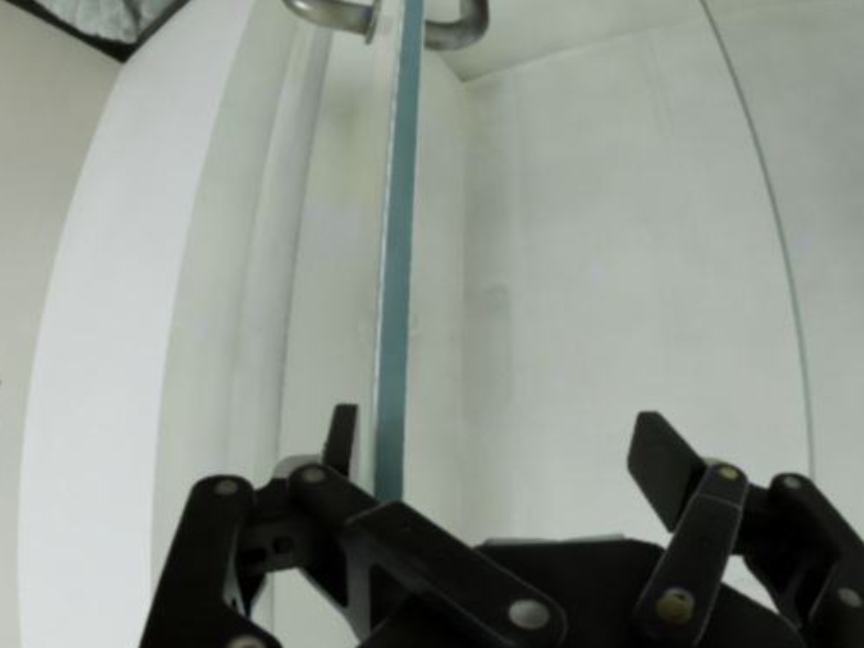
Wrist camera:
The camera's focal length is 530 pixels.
fingertips to the spot at pixel x=376, y=7: 23.3cm
EE-frame vertical error the spot at pixel x=432, y=30: up by 16.4cm
TCP to the spot at pixel x=432, y=30 along tool axis: 16.3cm
the spot at pixel x=432, y=30 side-to-side offset relative to the gripper: left by 1.1cm
